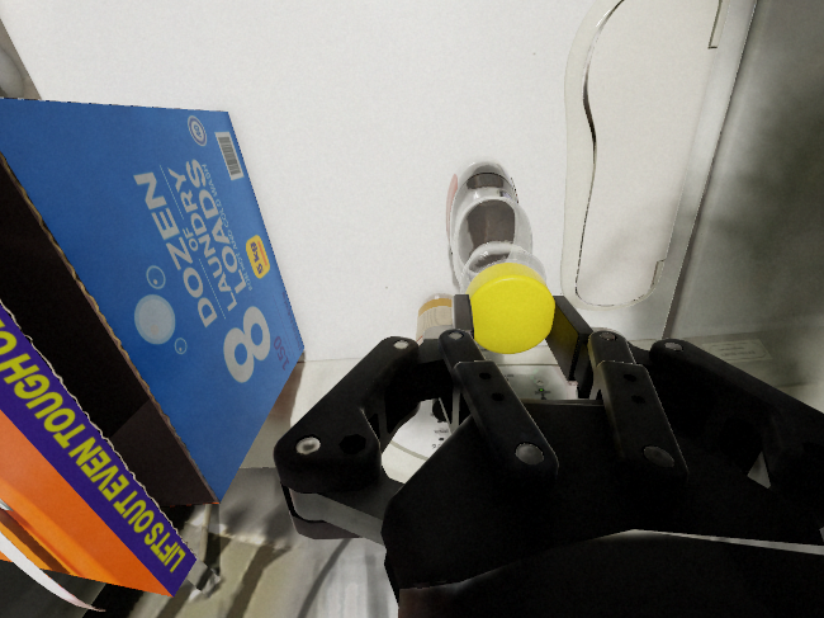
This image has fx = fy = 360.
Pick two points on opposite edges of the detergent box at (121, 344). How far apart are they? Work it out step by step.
Physical size ≈ 31.2 cm
Edge pixels: (121, 105), (121, 585)
Size in the image = 585 - 105 = 480 px
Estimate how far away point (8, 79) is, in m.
1.079
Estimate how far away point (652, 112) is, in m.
0.350
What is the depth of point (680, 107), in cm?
35.0
